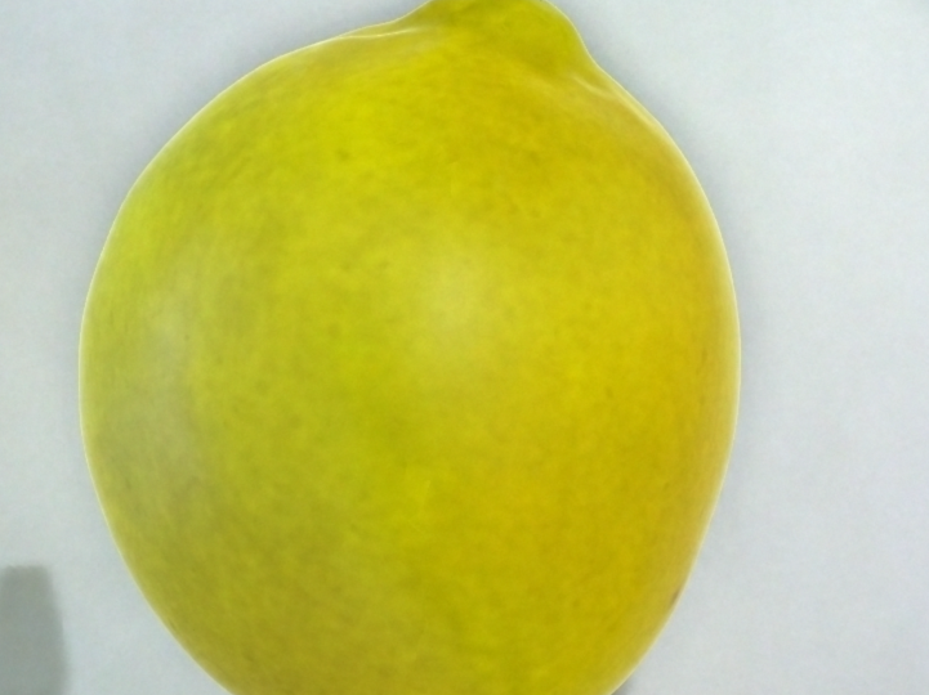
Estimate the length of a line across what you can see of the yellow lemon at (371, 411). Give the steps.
Physical span: about 6.2 cm
Edges: (104, 514), (731, 275)
Apparent span = sqrt((731 - 104)^2 + (514 - 275)^2) = 671 px
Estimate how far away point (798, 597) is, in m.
0.16
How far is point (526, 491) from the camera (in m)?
0.08
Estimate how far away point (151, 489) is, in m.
0.09
